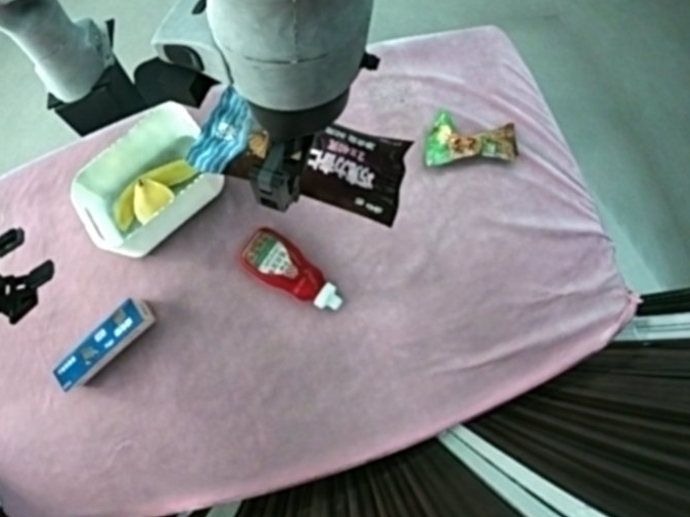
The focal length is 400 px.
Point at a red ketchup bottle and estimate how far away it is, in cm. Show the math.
Position in the image: (300, 278)
Edges: (247, 242), (321, 291)
Size in pixels = sqrt((321 - 247)**2 + (291 - 242)**2) = 89 px
Actual size ~ 14.0 cm
Distance from the camera = focal length * actual size / size in pixels = 400 * 14.0 / 89 = 62.9 cm
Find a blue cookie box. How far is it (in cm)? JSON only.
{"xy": [103, 343], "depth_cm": 52.1}
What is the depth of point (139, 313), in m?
0.546
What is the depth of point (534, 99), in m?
0.798
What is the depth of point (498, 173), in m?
0.740
